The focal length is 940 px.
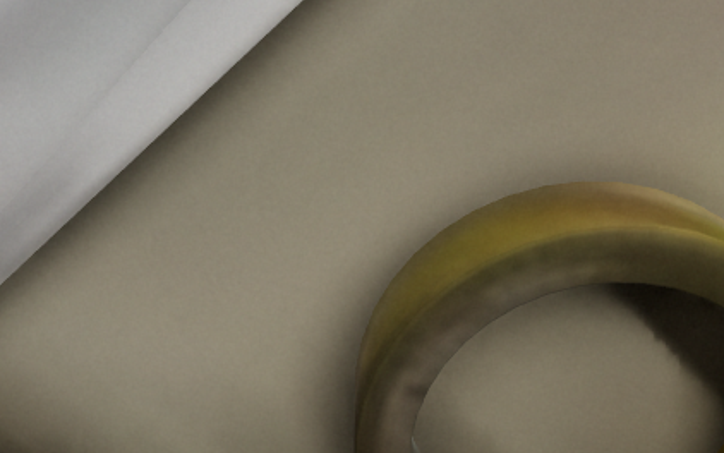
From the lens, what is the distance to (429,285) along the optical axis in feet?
0.54

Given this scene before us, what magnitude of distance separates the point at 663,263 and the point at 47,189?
0.347 ft

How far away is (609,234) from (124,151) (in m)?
0.08

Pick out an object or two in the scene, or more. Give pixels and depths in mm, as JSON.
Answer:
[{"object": "yellow tape roll", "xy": [618, 222], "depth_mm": 157}]

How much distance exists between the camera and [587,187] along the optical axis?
174mm

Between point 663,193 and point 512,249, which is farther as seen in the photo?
point 663,193

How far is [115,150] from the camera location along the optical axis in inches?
6.34

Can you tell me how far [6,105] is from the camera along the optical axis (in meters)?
0.15

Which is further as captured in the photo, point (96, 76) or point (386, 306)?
point (386, 306)

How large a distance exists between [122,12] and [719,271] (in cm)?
10.7

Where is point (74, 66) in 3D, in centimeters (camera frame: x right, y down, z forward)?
(-4.7, -2.6, 15.1)

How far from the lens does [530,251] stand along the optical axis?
157 millimetres

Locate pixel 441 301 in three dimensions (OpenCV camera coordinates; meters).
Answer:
(0.014, 0.013, 0.160)

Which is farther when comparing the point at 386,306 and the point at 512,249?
the point at 386,306

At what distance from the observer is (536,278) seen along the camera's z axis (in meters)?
0.16

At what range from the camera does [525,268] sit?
6.21 inches

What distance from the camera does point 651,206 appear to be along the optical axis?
16.6cm

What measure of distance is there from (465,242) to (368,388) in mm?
31
